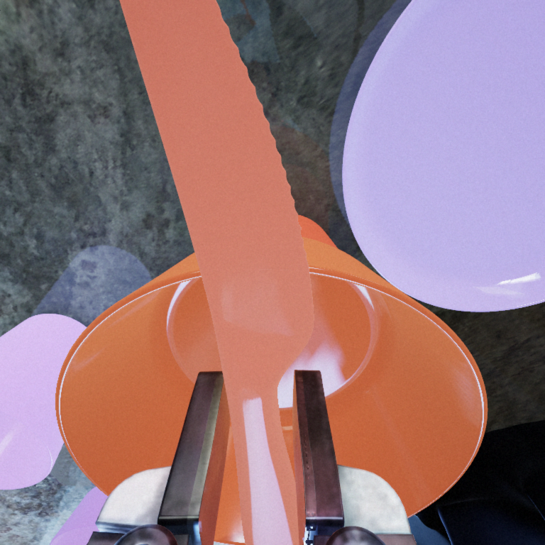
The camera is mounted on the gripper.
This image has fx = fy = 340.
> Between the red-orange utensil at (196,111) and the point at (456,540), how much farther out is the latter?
It's 10.1 inches farther away.
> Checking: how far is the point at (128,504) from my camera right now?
The camera is 2.5 inches from the point at (128,504).
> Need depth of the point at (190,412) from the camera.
The point at (190,412) sits about 3.1 inches away.
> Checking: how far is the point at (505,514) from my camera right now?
Roughly 12.8 inches.
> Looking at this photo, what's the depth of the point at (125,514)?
2.5 inches or so.
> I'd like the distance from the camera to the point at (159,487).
It's about 2.6 inches away.
